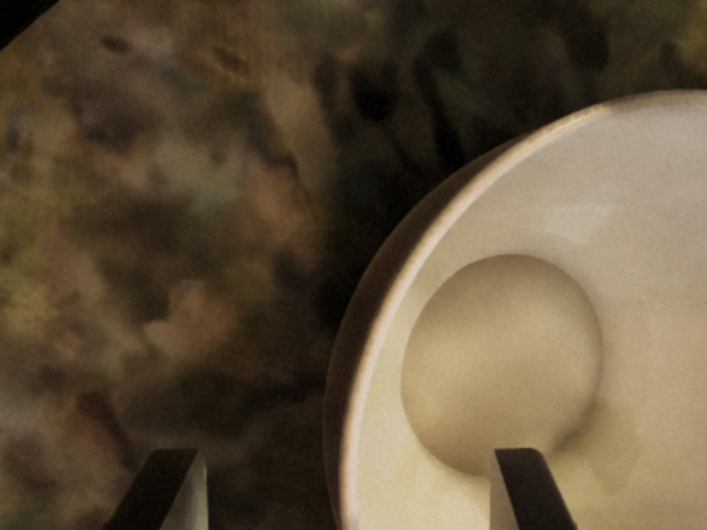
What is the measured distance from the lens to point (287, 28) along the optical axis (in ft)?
0.765

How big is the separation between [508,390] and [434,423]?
1.8 centimetres

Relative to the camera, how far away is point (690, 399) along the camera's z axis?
0.830 feet

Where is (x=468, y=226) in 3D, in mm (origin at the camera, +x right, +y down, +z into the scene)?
(22, -7, 232)

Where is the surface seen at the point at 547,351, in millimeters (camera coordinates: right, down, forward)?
(41, 18, 258)

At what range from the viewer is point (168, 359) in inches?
9.21

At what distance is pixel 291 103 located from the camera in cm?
23.5

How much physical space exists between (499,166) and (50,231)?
0.089 metres

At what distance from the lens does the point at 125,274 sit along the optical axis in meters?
0.229

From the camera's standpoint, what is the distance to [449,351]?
0.250 m

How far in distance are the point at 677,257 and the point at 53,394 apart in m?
0.124

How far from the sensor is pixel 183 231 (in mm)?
232

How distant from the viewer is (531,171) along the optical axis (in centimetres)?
22.6

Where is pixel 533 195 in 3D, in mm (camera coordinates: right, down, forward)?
(34, -13, 234)

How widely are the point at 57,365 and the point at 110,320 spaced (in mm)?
13

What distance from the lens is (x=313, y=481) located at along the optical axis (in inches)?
9.73

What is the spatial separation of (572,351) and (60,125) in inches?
4.53
